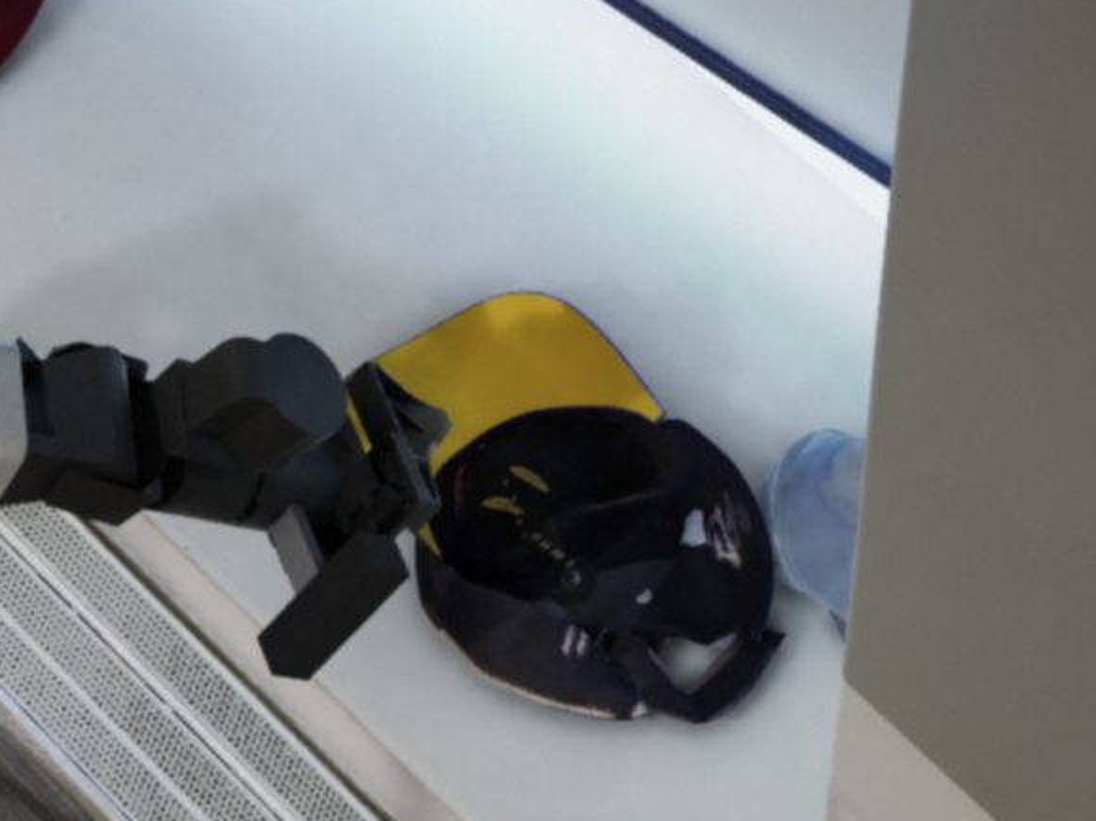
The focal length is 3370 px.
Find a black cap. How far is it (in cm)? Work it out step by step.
Position in the image: (522, 524)
Endpoints: (537, 292), (626, 720)
Size in the image = √((626 − 537)² + (720 − 292)²) = 437 px
Real size ≈ 25.9 cm
Depth = focal length × real size ÷ size in the image = 3370 × 25.9 ÷ 437 = 199.7 cm
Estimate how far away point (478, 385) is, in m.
1.941
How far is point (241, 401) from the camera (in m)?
1.654
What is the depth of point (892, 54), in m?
1.865
